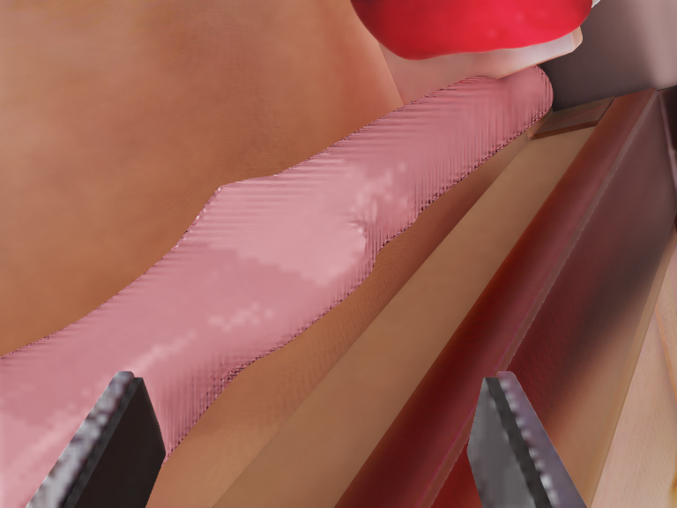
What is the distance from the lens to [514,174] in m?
0.72

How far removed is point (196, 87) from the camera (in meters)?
0.39

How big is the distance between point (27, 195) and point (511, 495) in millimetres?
346

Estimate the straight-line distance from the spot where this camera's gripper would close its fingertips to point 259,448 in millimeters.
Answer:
353

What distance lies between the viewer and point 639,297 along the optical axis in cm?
64.6

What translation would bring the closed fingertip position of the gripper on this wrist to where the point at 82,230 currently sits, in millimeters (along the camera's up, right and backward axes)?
(58, -187, -217)

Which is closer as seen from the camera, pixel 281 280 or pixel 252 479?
pixel 281 280

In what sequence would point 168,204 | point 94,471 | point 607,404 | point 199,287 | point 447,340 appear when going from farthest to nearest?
point 607,404 → point 447,340 → point 168,204 → point 199,287 → point 94,471

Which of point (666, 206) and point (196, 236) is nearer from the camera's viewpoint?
point (196, 236)

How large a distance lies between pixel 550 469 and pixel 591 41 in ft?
2.93

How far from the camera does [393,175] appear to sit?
1.061ft

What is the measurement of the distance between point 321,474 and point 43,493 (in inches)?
12.69

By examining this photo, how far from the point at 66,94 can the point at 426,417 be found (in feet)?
1.23

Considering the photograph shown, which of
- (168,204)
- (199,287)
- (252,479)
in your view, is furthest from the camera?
(252,479)

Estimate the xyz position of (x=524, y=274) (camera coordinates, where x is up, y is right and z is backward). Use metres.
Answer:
(-0.022, 0.197, -0.459)

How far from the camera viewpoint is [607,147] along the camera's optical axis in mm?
627

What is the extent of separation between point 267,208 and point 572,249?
0.37m

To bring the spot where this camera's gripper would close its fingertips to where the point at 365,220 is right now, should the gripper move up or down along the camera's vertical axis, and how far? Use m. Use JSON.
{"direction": "up", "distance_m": 0.063}

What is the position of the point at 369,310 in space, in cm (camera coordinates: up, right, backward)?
(-6.9, 3.8, -52.7)

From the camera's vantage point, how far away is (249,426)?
16.36 inches

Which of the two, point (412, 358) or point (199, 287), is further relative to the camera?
point (412, 358)

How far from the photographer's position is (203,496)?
15.10 inches

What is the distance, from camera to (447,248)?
23.75 inches

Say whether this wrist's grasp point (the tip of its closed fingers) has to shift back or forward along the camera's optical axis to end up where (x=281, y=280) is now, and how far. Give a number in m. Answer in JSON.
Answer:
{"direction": "forward", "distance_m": 0.147}

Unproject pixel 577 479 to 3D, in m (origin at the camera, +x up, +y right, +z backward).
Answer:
(-0.247, 0.263, -0.476)

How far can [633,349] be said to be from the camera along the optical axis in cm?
65.1

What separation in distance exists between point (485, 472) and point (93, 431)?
3.39 inches
